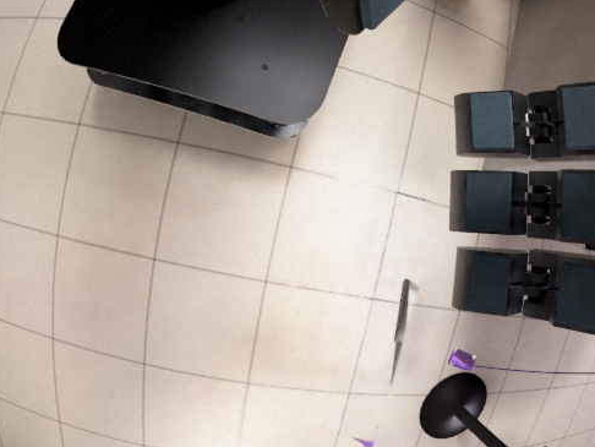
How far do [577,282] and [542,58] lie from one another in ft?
4.177

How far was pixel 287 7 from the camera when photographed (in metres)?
0.665

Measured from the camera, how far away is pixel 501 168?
1.054 metres

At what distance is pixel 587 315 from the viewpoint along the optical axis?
89 mm

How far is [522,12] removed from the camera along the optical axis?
1114 mm

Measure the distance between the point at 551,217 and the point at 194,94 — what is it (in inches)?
26.48

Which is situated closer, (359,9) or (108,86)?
(359,9)

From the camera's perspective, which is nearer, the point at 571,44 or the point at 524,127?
the point at 524,127

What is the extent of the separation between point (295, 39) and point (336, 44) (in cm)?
8.5

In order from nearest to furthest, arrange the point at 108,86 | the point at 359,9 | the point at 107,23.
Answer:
the point at 359,9 → the point at 107,23 → the point at 108,86

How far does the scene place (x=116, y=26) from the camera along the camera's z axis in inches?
24.49

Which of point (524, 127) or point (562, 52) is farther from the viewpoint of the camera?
point (562, 52)

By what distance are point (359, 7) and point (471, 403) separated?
1524 millimetres

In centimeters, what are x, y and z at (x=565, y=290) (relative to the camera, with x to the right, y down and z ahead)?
(9.1, 2.3, 9.7)

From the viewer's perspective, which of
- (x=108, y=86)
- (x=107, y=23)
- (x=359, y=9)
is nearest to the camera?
(x=359, y=9)

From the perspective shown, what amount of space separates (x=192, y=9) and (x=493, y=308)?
772 millimetres

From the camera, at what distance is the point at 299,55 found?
0.677 meters

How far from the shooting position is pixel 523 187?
0.384 ft

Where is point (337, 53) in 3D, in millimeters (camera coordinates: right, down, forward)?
(74, -355, 686)

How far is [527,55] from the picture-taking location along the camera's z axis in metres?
1.034

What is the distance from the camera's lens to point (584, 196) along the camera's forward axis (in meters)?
0.092

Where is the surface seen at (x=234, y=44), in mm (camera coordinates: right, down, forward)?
(-137, -359, 659)

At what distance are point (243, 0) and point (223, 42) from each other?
0.351ft
